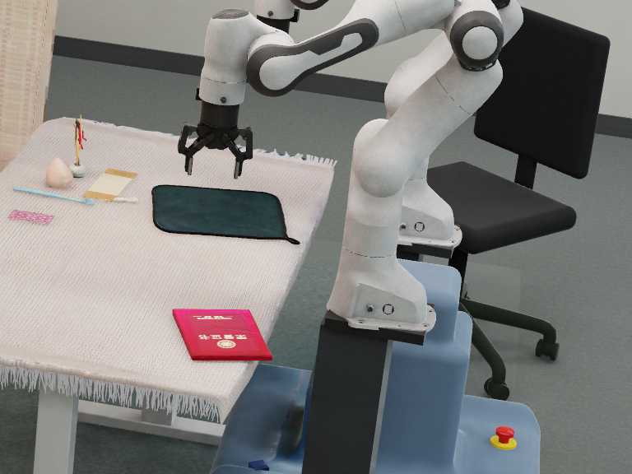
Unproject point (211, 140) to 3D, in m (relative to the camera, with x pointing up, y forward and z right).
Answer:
(0.189, 4.047, -0.204)

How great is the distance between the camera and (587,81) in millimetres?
5703

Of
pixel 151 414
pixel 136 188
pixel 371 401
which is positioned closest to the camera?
pixel 371 401

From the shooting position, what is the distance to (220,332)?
13.300 feet

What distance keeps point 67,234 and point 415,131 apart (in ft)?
2.884

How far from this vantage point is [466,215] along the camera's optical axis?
5.637 metres

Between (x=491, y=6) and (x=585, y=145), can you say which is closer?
(x=491, y=6)

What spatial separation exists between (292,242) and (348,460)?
1.806 feet

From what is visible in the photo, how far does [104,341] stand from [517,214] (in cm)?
198.1

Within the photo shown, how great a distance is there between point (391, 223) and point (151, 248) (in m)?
0.605

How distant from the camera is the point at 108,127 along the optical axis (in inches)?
203.32

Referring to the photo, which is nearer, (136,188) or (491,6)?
(491,6)

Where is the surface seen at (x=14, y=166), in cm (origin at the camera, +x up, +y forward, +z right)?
(16.4, 482.5, -70.5)

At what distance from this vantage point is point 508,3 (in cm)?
439.6

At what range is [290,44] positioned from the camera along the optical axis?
390.2 centimetres

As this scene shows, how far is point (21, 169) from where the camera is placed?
15.783 feet

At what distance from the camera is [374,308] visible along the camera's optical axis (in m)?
4.157
